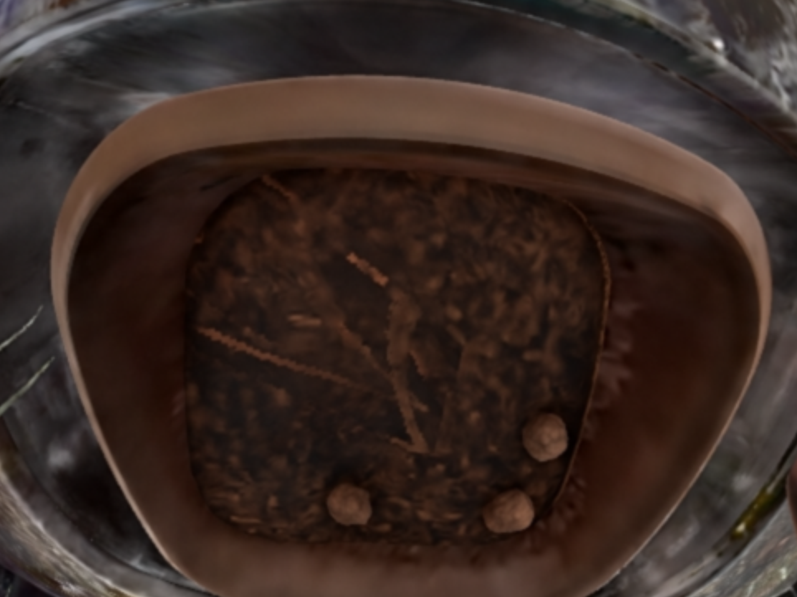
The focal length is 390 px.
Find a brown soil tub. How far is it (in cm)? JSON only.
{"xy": [457, 277], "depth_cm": 14.0}
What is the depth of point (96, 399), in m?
0.089
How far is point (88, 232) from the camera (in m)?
0.066
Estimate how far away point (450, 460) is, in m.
0.164
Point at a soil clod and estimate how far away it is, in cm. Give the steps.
Pixel: (346, 505)
Endpoints: (327, 506), (368, 502)
Size in pixels = sqrt((368 - 327)^2 + (506 - 502)^2) = 41 px
Actual size ≈ 1.8 cm
Depth = focal length * actual size / size in pixels = 390 * 1.8 / 41 = 17.1 cm
